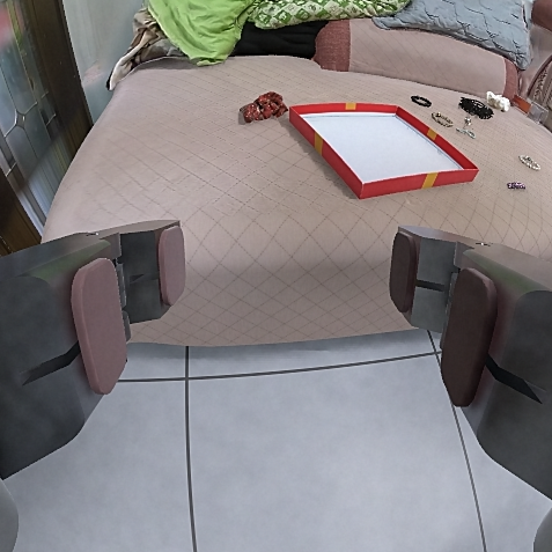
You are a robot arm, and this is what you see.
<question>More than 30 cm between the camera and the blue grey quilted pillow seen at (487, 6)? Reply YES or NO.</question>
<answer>YES</answer>
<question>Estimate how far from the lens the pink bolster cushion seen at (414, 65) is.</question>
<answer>approx. 88.3 cm</answer>
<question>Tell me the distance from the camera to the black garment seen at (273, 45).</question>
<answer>approx. 86.9 cm</answer>
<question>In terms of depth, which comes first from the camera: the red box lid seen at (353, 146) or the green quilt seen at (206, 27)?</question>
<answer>the red box lid</answer>
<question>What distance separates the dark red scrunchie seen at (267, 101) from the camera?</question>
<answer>approx. 59.5 cm</answer>
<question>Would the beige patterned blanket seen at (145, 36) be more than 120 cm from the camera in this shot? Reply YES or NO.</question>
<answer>NO</answer>
